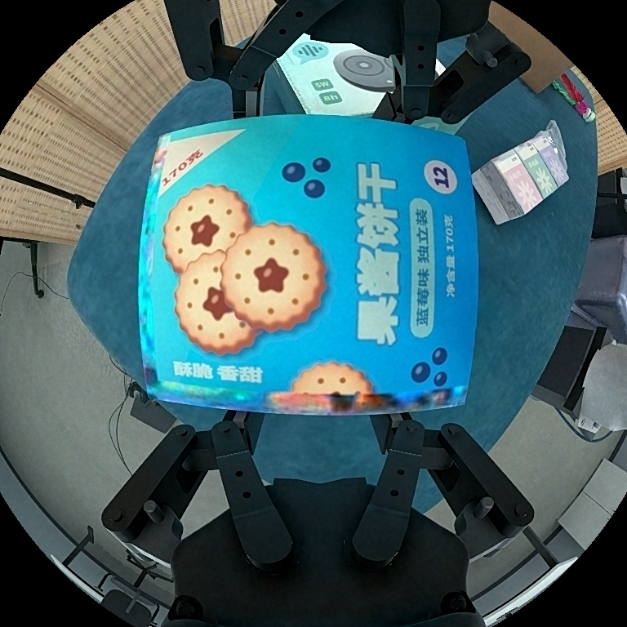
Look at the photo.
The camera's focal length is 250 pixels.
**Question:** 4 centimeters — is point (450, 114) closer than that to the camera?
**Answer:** no

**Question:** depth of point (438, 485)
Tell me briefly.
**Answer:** Somewhere near 8.0 centimeters.

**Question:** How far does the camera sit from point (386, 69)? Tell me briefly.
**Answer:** That's 14.0 centimeters.

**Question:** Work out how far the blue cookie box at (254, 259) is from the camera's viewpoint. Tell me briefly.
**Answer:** That's 9.6 centimeters.

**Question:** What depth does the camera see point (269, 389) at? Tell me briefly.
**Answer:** Depth: 10.1 centimeters.

